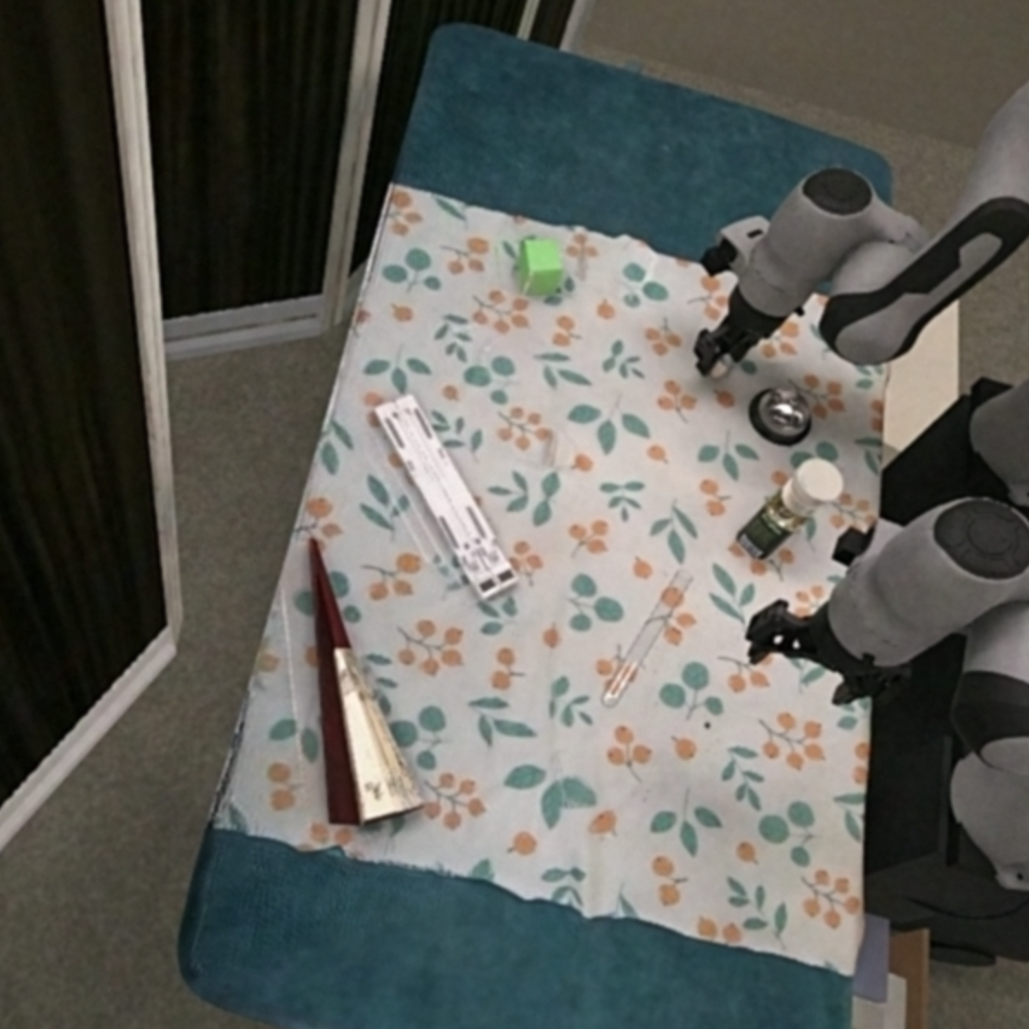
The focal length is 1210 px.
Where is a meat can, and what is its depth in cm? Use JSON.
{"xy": [779, 530], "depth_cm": 142.1}
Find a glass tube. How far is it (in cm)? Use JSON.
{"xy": [651, 625], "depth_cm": 141.6}
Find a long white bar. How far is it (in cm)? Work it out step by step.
Location: (419, 459)
Endpoints: (392, 401), (499, 589)
Span in the image = √((499 − 392)² + (589 − 401)²) = 216 px
Actual span ≈ 27.3 cm
Distance = focal length × actual span / span in the image = 1210 × 27.3 / 216 = 152.9 cm
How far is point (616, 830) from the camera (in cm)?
132.4
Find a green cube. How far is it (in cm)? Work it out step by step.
Location: (543, 272)
Endpoints: (539, 240), (539, 295)
Span in the image = 295 − 240 = 55 px
Actual span ≈ 7.1 cm
Distance = focal length × actual span / span in the image = 1210 × 7.1 / 55 = 156.2 cm
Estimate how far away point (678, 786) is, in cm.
135.8
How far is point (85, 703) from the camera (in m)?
1.832
